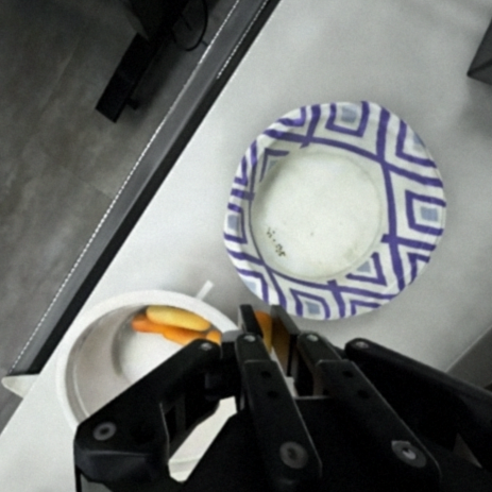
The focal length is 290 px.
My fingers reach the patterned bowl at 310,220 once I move 0.06 m to the right, 0.05 m up and 0.08 m forward.
